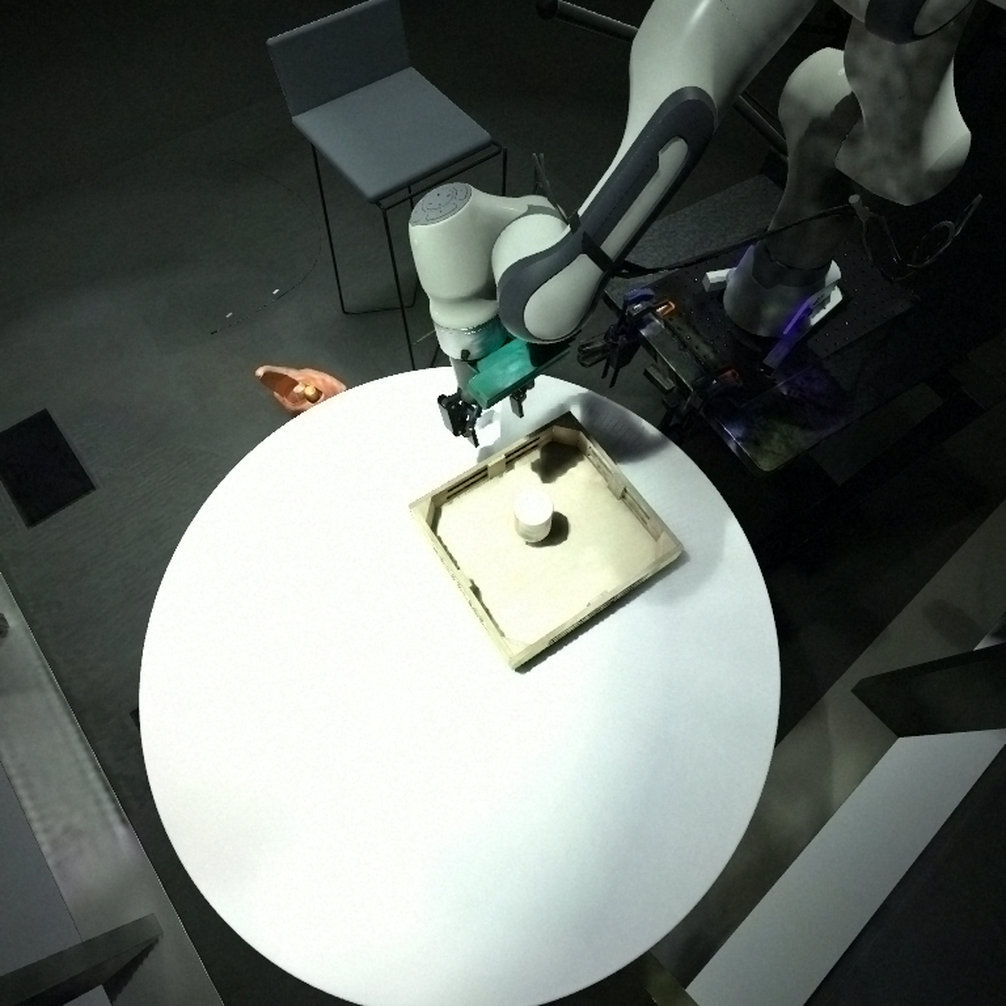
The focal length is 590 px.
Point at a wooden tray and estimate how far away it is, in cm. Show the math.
Position in the image: (504, 584)
Edge pixels: (458, 588), (626, 477)
Size in the image = √((626 - 458)² + (588 - 477)²) = 201 px
Real size ≈ 30.1 cm
Depth = focal length · real size / size in the image = 590 · 30.1 / 201 = 88.4 cm
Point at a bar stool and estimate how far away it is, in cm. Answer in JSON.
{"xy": [367, 113], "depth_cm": 168.1}
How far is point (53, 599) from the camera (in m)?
1.921
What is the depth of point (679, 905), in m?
0.716
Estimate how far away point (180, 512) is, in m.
2.054
